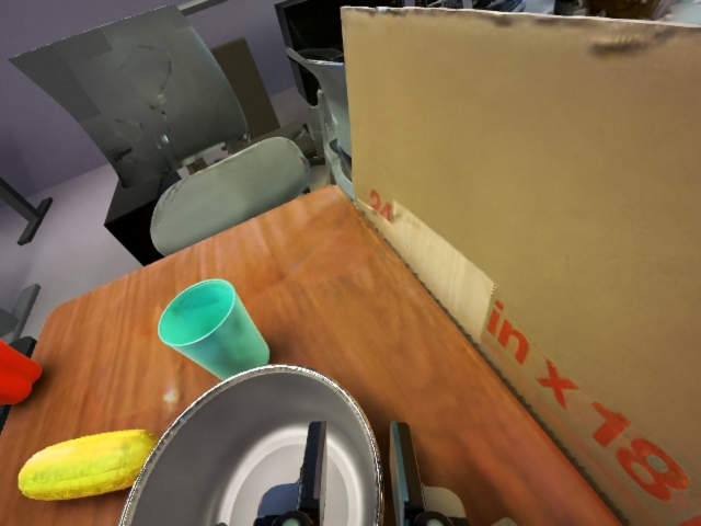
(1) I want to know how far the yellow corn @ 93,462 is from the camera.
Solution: 191mm
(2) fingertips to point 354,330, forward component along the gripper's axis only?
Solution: 112mm
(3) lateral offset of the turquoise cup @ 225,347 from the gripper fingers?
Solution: 79mm left
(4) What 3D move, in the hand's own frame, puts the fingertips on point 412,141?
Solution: 43mm right, 126mm up, 153mm forward
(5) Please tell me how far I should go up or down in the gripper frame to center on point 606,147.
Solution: 116mm up
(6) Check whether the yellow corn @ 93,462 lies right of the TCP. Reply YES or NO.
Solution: NO
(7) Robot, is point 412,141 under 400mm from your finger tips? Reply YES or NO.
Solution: YES
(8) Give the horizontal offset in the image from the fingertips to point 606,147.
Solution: 94mm right
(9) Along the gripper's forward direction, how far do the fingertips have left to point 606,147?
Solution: 23mm
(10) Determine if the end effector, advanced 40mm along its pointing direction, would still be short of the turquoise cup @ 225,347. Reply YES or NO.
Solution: YES
